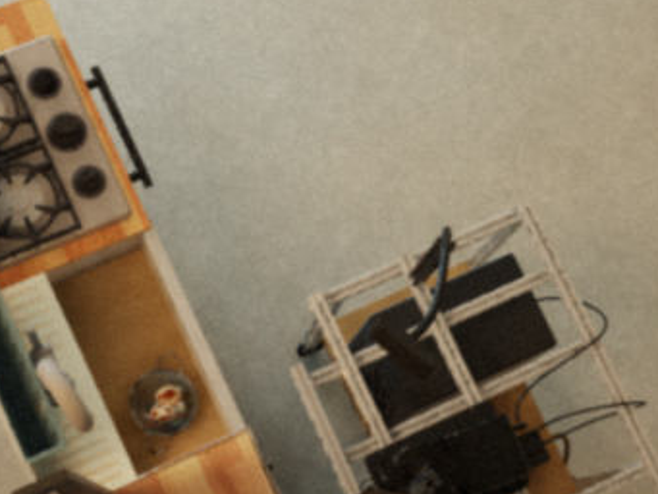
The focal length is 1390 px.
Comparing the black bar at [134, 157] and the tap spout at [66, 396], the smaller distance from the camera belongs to the tap spout.
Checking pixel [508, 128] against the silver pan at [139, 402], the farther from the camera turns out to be pixel [508, 128].
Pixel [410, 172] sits 2.59 m from the camera.
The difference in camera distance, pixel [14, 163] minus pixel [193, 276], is -0.55 m.
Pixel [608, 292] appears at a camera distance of 2.58 m.
